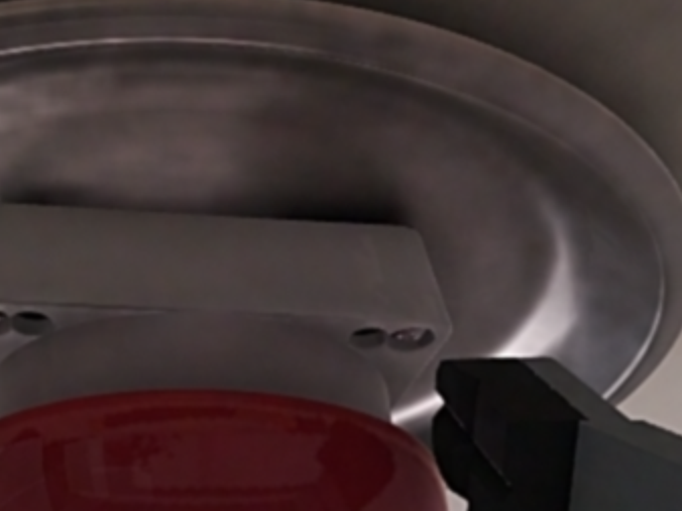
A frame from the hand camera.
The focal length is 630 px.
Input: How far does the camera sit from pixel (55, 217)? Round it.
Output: 10 centimetres.
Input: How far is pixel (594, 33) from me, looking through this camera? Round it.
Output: It's roughly 10 centimetres from the lens.
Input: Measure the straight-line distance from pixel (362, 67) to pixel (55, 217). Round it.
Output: Estimated: 6 centimetres.
